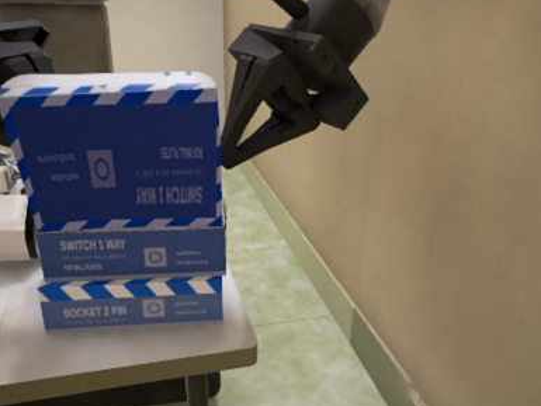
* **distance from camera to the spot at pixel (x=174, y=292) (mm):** 326
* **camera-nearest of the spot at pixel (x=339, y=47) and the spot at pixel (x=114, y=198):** spot at pixel (x=114, y=198)
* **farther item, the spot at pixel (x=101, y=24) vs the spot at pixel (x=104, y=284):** spot at pixel (x=101, y=24)
